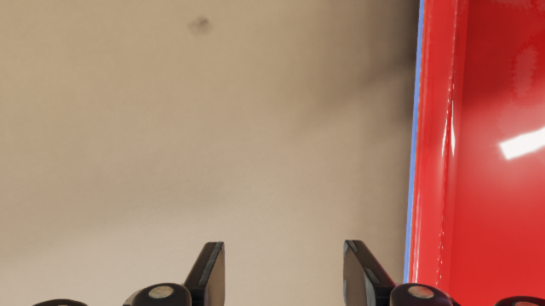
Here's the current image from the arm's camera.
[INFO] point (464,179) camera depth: 19.6 cm
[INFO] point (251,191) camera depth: 22.0 cm
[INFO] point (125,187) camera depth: 22.9 cm
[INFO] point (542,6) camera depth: 18.2 cm
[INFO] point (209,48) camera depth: 21.3 cm
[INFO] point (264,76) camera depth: 21.2 cm
